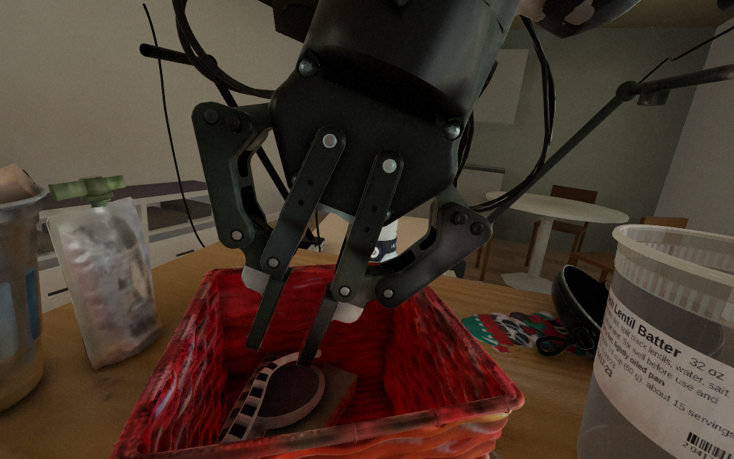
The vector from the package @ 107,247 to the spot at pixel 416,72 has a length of 24.2 cm.
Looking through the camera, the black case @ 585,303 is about 37.0 cm away.
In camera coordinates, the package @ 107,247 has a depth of 23.3 cm.
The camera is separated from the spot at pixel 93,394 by 21.1 cm.
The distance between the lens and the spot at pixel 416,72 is 10.8 cm.
